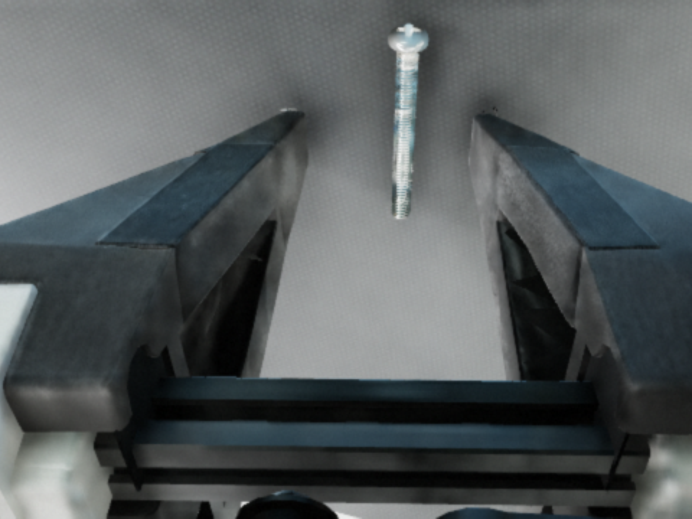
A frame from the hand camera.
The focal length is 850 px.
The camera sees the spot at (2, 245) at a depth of nine centimetres.
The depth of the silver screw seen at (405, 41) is fourteen centimetres.
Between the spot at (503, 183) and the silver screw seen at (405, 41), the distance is three centimetres.
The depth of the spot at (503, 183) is fourteen centimetres.
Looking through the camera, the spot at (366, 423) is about nine centimetres away.
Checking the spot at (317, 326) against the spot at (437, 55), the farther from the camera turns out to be the spot at (317, 326).
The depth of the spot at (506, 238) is fourteen centimetres.
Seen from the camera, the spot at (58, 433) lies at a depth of eight centimetres.
